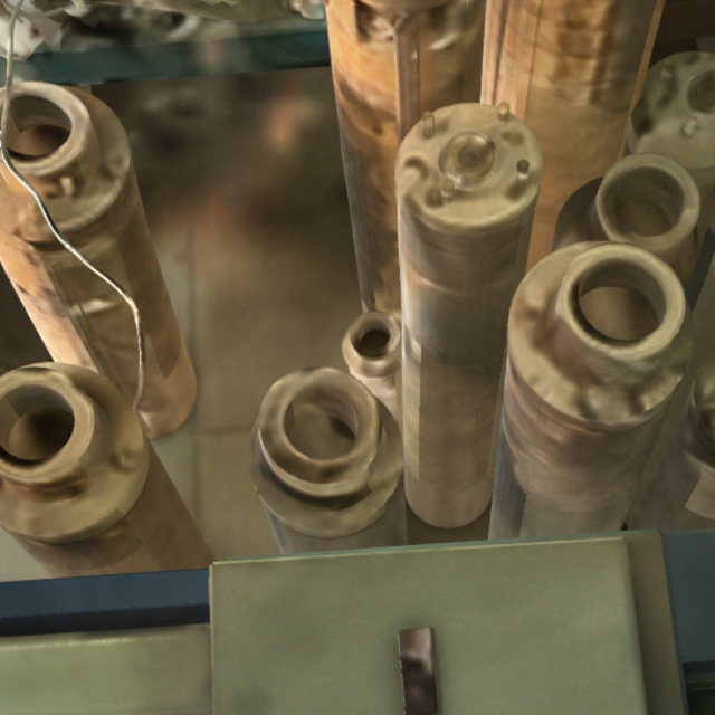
Find the depth of the small rectangular block at <412, 675>.
A: 38 centimeters
B: 21 centimeters
C: 69 centimeters
Answer: C: 69 centimeters
Give me the depth of the surface at <239, 705>.
A: 130 centimeters
B: 70 centimeters
Answer: B: 70 centimeters
The surface at <419, 555> is how far from the camera?
A: 261 centimeters
B: 137 centimeters
C: 72 centimeters
D: 498 centimeters
Answer: C: 72 centimeters
Length of the straight line joining the small rectangular block at <412, 675> and the surface at <419, 555>?
A: 6 centimeters
B: 3 centimeters
C: 11 centimeters
Answer: A: 6 centimeters
